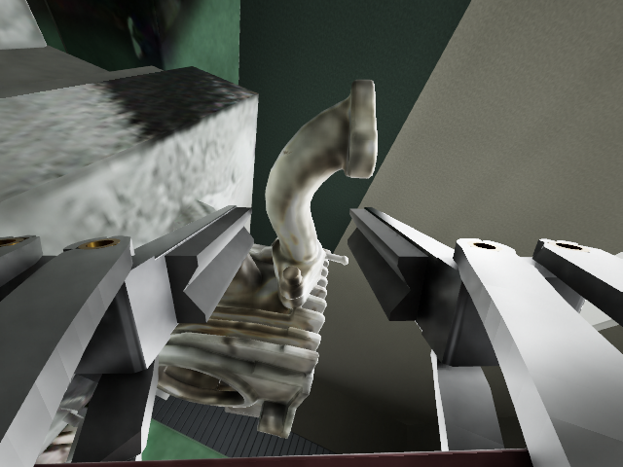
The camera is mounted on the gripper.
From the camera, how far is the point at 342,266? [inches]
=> 50.0 in
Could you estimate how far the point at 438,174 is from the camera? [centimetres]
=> 78.9 cm
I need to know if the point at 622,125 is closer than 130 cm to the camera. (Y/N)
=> Y
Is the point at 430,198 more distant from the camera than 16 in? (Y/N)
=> Y
